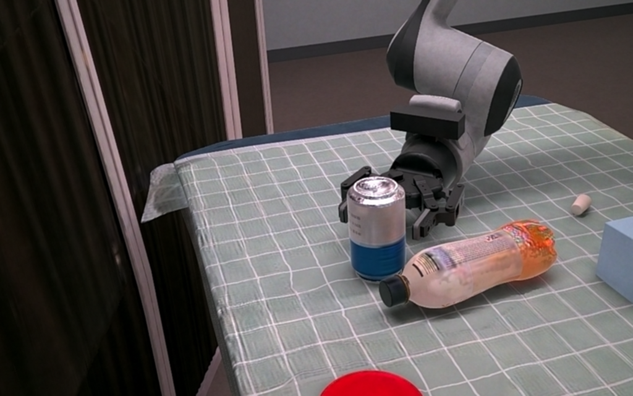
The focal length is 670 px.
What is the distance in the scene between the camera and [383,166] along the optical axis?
105.4 cm

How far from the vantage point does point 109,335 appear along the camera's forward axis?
1.093 meters

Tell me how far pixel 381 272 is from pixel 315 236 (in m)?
0.143

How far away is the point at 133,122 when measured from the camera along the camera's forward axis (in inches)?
44.07

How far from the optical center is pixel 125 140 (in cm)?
109.1

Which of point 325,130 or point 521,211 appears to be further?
point 325,130

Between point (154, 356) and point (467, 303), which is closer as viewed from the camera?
point (467, 303)

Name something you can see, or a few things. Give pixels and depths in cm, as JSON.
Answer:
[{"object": "plastic bottle", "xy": [522, 255], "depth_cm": 73.1}]

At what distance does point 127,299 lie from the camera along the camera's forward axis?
1.104 metres

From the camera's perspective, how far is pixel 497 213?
2.968 ft

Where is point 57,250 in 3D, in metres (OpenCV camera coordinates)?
(-0.379, 0.077, 0.984)

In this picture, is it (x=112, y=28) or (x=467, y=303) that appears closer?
(x=467, y=303)

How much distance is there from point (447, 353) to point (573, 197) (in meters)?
0.387

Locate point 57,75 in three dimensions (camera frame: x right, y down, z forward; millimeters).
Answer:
(-357, -168, 928)

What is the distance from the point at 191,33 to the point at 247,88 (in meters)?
0.411

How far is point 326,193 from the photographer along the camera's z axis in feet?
3.231

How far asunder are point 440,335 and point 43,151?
1.963 ft

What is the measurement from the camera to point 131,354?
44.93 inches
